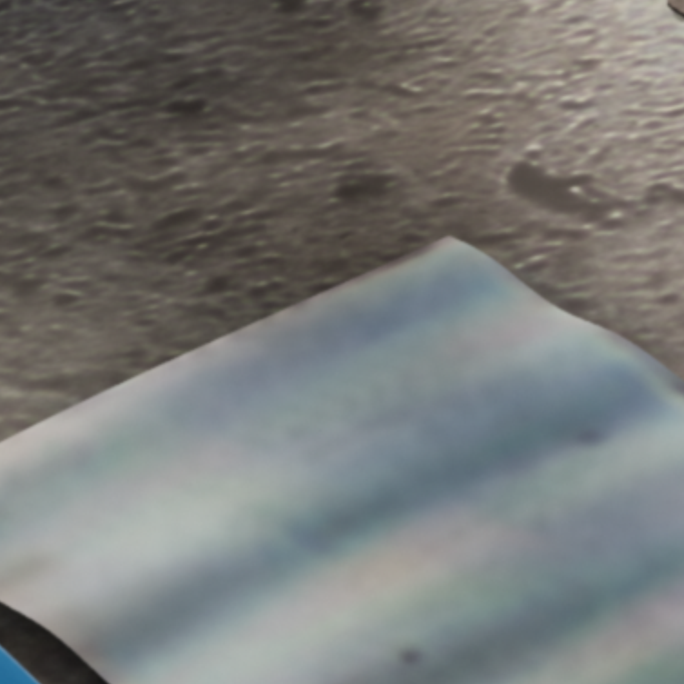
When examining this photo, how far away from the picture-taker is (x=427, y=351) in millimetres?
1381

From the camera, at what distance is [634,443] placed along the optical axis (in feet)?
4.394

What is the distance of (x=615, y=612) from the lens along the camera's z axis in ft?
4.189

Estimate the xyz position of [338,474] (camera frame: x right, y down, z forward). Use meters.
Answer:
(-0.001, 0.032, 1.328)

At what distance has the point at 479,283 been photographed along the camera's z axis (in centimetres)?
140.5

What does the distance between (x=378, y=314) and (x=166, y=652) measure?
0.492ft

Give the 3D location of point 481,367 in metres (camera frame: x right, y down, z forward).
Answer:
(0.035, 0.006, 1.371)

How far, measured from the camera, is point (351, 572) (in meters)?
1.298

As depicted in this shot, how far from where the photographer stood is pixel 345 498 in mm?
1320

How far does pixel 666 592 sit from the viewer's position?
50.49 inches

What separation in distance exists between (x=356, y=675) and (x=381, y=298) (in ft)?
0.542

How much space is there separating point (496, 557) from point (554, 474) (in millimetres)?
42

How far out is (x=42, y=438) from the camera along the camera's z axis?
1.347 m

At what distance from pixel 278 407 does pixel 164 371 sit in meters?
0.033

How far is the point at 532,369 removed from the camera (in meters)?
1.367

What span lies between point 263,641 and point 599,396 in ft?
0.419

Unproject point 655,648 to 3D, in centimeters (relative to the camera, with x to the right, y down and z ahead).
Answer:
(7.2, 7.0, 126.0)
